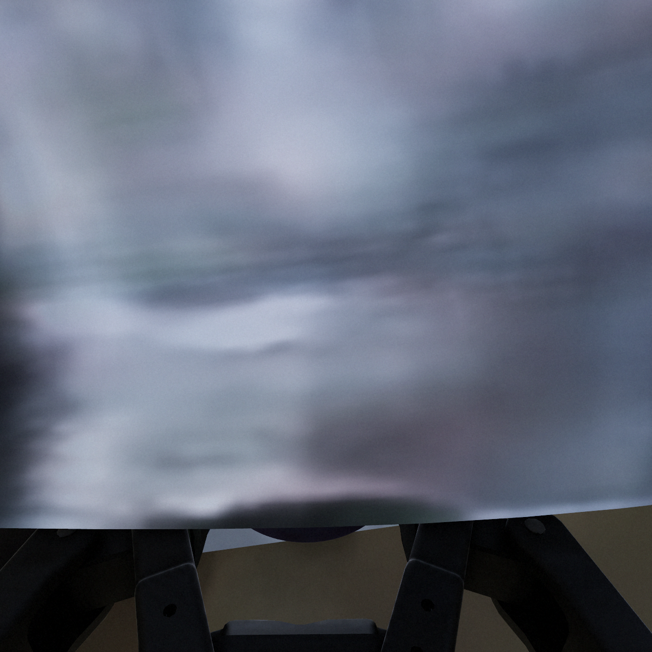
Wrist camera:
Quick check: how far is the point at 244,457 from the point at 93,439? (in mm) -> 33 mm.
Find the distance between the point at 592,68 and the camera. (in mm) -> 84 mm.
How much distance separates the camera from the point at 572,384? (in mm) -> 91 mm.
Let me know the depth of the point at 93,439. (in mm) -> 95 mm.
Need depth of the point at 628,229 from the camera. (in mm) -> 87 mm.
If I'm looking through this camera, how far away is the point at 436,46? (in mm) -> 85 mm.
